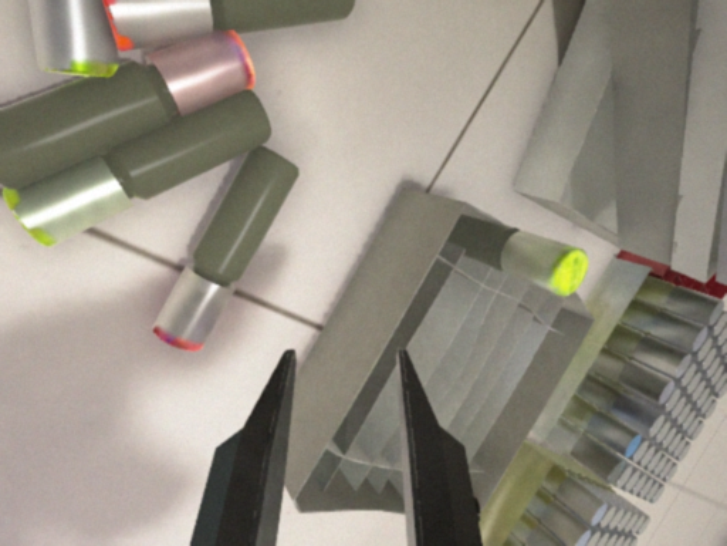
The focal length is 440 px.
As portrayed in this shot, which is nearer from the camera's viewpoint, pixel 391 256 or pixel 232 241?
pixel 232 241

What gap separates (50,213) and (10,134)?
0.86 inches

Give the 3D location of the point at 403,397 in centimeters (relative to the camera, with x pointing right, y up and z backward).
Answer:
(1.0, -3.1, -10.8)

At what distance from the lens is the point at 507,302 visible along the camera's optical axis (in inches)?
9.51

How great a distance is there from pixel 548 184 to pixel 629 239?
2.98 inches

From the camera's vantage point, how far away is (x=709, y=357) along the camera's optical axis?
1.036ft

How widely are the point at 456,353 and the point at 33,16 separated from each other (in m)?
0.212

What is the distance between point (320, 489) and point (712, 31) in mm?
256

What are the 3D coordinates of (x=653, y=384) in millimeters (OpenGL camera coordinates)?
(192, -74, -289)

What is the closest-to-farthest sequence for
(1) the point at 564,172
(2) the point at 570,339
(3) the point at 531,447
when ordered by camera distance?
1. (1) the point at 564,172
2. (2) the point at 570,339
3. (3) the point at 531,447

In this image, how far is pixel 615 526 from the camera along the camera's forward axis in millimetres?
336

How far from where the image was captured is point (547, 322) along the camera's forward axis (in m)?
0.265

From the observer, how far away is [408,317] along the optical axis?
20.7cm

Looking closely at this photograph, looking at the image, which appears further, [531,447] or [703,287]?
[703,287]

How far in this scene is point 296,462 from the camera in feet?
0.610

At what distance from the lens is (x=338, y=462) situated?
203 millimetres

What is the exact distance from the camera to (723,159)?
0.195 m
